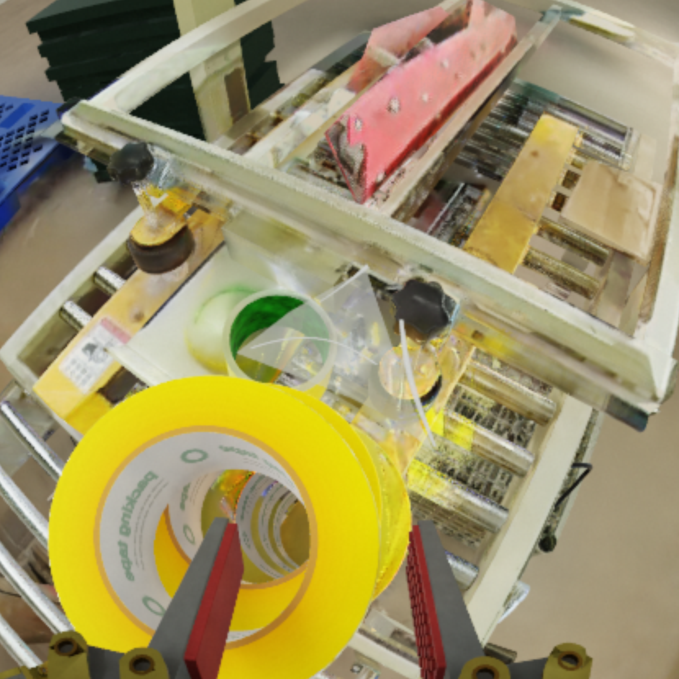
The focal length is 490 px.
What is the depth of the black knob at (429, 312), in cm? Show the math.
Actual span: about 4.2 cm
Edges: (389, 312), (453, 312)
Span in the image = 453 - 389 = 64 px
Depth = focal length * actual span / span in the image = 490 * 4.2 / 64 = 32.2 cm
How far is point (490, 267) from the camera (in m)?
0.35
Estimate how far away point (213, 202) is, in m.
0.44
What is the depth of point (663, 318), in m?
0.35
